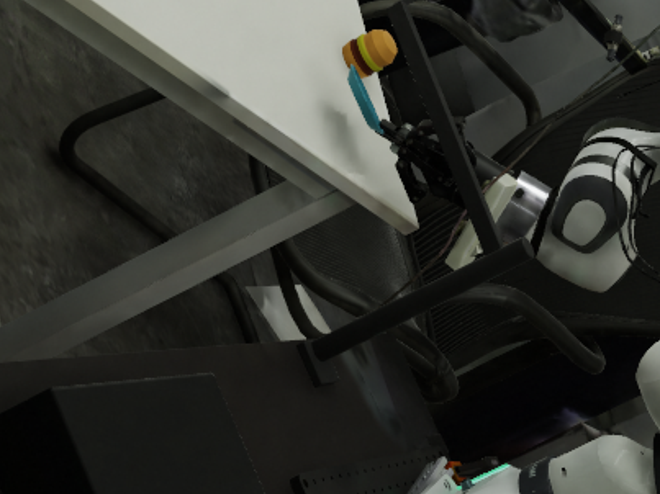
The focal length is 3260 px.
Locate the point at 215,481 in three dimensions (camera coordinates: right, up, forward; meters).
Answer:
(-0.113, -0.232, 3.231)

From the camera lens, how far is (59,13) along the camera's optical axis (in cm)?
369.6

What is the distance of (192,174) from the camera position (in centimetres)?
573.5

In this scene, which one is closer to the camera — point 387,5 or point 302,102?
point 302,102

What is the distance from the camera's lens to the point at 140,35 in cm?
369.1

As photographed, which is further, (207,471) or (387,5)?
(387,5)

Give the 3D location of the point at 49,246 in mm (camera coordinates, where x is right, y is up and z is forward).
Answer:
(-439, 1, 5127)

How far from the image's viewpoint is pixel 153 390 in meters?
3.201

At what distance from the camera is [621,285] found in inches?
200.25

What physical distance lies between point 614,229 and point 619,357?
77.39 inches

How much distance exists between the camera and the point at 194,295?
5515 millimetres

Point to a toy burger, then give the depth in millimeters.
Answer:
(366, 53), 4213 millimeters

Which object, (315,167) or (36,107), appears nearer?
(315,167)

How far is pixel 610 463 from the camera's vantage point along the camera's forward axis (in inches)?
147.33

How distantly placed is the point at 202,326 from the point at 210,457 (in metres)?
2.245

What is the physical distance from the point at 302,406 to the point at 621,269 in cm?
52.9

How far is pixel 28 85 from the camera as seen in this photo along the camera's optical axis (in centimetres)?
531.8

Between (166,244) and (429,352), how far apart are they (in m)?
0.745
